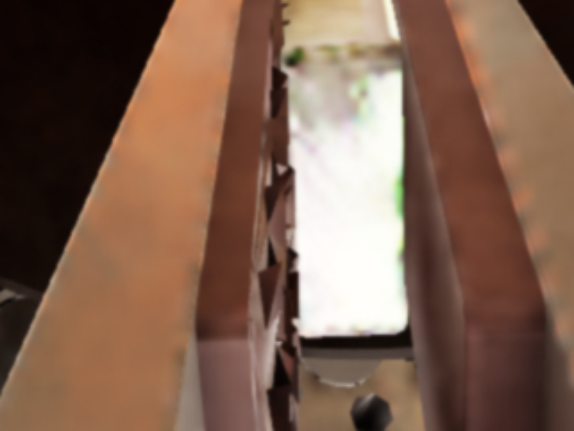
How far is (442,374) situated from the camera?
5.5cm

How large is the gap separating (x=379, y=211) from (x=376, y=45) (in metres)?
0.01

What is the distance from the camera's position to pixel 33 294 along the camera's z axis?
19.0 cm

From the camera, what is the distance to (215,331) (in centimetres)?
4.5

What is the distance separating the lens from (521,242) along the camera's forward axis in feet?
0.16

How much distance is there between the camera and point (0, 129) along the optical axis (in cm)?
19.2

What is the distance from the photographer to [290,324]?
6.1cm

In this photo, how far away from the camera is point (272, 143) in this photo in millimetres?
65

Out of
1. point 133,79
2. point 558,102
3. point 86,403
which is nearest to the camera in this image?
point 86,403

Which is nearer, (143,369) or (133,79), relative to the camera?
(143,369)

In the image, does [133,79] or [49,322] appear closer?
[49,322]

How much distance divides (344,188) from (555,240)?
3.3 centimetres

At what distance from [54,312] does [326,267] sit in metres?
0.04

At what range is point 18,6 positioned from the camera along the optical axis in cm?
20.0

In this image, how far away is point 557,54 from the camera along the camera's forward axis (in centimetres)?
18.5

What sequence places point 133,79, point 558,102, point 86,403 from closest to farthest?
point 86,403 → point 558,102 → point 133,79

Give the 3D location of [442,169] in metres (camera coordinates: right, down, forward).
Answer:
(0.007, -0.002, 0.055)

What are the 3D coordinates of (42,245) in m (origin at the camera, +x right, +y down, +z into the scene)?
(-0.038, 0.005, 0.189)

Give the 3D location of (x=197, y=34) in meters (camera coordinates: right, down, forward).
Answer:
(-0.005, -0.011, 0.071)

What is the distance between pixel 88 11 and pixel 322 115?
0.456ft
